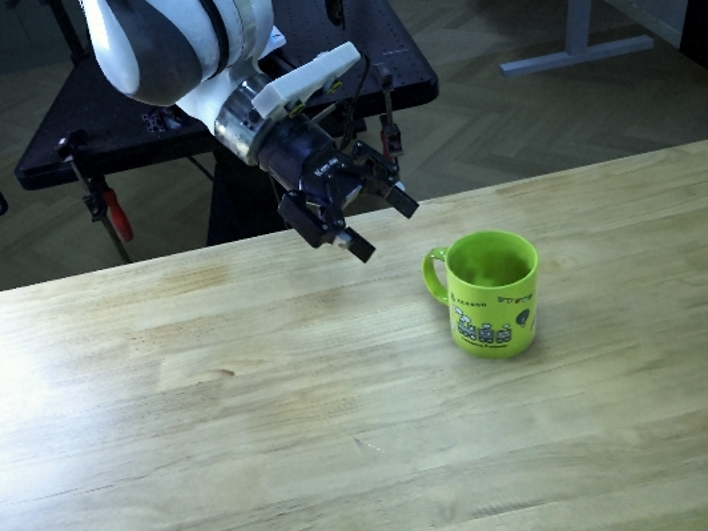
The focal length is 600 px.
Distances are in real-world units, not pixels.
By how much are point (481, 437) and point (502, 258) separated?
0.180 metres

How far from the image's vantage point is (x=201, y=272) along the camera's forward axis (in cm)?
77.4

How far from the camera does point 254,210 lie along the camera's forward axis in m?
1.091

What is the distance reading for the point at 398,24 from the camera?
3.855ft

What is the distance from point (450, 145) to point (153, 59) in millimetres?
1836

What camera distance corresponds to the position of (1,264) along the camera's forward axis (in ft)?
6.944

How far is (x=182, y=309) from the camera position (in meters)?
0.724

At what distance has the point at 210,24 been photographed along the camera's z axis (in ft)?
1.743

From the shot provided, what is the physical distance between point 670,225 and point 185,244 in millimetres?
1624

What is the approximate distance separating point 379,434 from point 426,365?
0.090 meters

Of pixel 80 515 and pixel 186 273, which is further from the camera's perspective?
pixel 186 273

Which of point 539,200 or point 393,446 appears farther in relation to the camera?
point 539,200

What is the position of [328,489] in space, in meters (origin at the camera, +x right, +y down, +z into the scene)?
(-0.022, 0.191, 0.514)

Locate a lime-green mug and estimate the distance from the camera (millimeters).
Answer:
[482,262], 615 millimeters

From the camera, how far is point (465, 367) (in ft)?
1.933

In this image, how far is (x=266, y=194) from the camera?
3.522 feet

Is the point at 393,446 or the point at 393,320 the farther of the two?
the point at 393,320

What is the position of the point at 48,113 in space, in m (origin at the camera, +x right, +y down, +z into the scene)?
(-0.568, -0.282, 1.120)
